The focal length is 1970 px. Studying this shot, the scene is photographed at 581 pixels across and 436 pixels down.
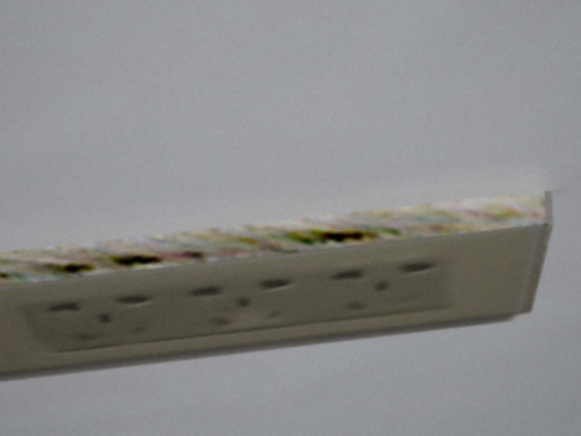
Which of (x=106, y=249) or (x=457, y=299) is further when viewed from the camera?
(x=457, y=299)

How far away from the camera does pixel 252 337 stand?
533mm

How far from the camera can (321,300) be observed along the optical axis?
0.51 metres

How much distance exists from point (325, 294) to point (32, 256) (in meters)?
0.08

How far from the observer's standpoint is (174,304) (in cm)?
49.8

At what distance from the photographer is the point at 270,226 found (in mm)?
471

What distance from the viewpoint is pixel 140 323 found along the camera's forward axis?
1.671 ft

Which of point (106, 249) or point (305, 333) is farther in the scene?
point (305, 333)

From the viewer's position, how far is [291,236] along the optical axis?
18.53 inches

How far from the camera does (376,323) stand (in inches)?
20.95

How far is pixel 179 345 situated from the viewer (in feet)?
1.75

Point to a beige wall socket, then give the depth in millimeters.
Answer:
[417, 258], 484 millimeters

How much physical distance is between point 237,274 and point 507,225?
67 millimetres

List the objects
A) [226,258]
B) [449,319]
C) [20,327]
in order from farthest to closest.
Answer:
[449,319]
[20,327]
[226,258]

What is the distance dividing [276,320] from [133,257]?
2.46 inches

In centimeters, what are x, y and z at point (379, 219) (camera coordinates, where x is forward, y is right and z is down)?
(47.1, 2.1, 0.0)

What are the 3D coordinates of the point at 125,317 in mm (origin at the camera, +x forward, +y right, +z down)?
(503, -42, 25)

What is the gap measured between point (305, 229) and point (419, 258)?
3.2 cm
